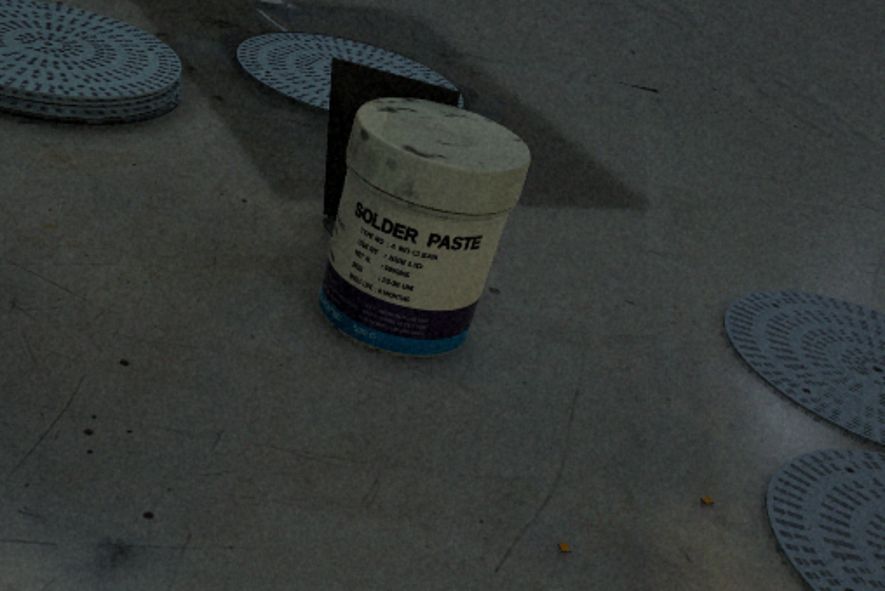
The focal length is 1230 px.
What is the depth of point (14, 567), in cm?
30.5
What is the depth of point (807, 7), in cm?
118.3
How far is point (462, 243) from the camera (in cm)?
41.4
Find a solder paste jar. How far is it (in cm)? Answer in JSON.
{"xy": [401, 292], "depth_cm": 42.1}
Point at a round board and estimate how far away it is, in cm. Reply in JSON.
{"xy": [847, 360], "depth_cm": 51.0}
